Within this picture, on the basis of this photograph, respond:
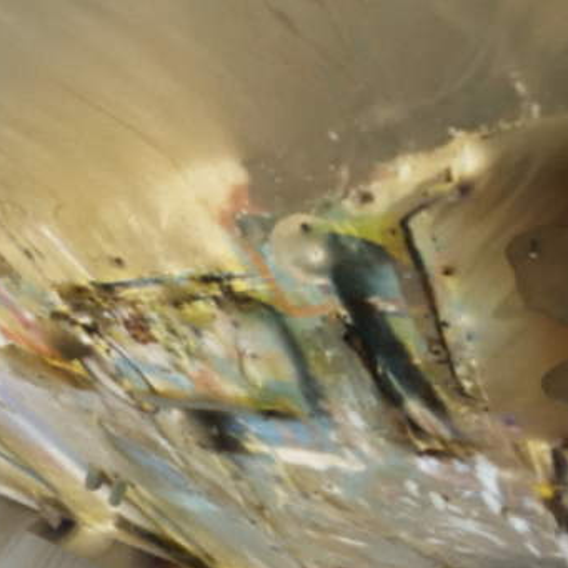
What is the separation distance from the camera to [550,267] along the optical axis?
386 millimetres

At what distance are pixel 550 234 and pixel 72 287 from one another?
63.0cm

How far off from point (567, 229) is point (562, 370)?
6.25 inches

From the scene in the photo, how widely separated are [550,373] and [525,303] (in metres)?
0.093

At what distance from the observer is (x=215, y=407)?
772mm

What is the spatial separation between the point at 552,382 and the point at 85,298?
62.9cm

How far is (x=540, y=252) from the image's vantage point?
0.385m

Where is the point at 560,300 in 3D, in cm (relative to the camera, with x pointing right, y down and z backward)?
(22.1, 1.3, -40.1)

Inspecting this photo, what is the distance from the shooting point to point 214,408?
2.545 feet

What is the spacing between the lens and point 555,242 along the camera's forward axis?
379 millimetres

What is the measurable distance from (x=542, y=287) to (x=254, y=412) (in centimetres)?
47.1

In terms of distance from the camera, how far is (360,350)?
1.776ft

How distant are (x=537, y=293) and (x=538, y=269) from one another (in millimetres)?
28

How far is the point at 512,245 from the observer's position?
396 mm

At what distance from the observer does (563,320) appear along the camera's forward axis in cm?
42.8

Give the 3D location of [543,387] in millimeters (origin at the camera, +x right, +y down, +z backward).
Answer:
(252, 103, -487)

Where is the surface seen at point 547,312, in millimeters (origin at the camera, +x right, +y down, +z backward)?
(222, 24, -423)

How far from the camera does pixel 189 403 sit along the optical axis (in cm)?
80.5
